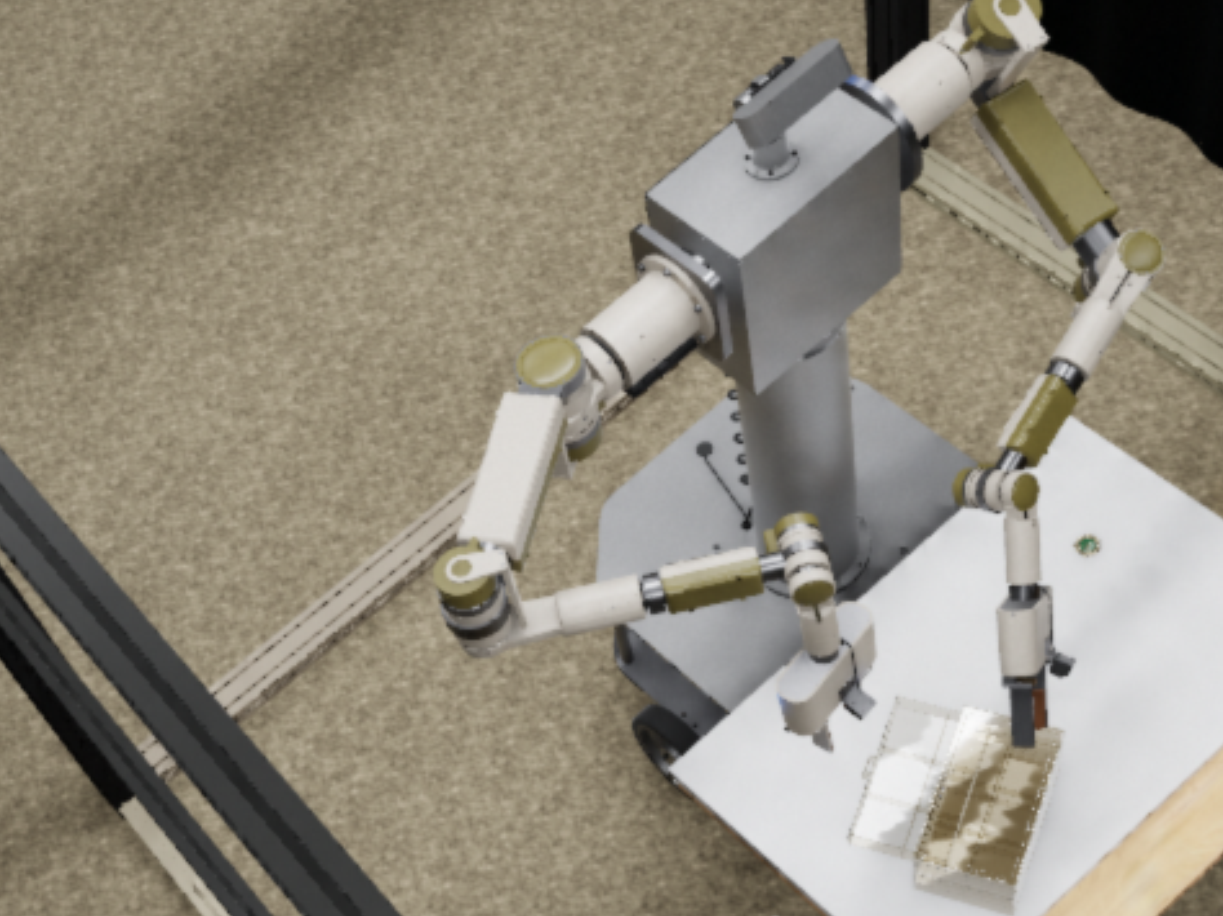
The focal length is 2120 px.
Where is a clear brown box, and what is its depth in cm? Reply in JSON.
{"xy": [924, 765], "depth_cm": 279.1}
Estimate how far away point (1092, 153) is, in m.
4.022
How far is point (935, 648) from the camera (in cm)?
294.5
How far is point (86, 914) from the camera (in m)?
3.716
